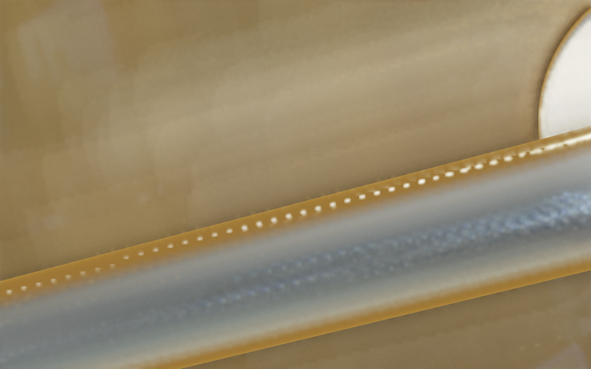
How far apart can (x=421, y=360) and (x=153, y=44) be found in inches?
2.88

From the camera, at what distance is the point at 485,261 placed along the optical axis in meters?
0.18

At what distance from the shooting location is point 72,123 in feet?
0.81

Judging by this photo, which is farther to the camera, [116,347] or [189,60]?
[189,60]

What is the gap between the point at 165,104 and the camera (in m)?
0.24

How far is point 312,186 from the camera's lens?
0.792 ft

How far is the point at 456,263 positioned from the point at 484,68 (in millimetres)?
63

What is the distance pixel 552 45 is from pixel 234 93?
5.5 cm

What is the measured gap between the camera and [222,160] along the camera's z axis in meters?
0.24

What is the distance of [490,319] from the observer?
9.44 inches

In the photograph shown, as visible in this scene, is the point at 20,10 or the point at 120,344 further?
the point at 20,10

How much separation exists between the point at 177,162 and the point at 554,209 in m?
0.09

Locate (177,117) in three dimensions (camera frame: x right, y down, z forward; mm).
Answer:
(-21, -12, 244)

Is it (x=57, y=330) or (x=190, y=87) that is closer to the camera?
(x=57, y=330)

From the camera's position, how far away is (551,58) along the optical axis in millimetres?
231

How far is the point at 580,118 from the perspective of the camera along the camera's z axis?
0.23m

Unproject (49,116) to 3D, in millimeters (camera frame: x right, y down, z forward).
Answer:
(-44, -12, 248)

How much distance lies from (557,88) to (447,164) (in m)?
0.05

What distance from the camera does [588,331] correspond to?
0.24 metres

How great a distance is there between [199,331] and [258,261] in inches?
0.51

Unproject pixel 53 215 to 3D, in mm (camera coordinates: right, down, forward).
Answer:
(-44, 6, 251)
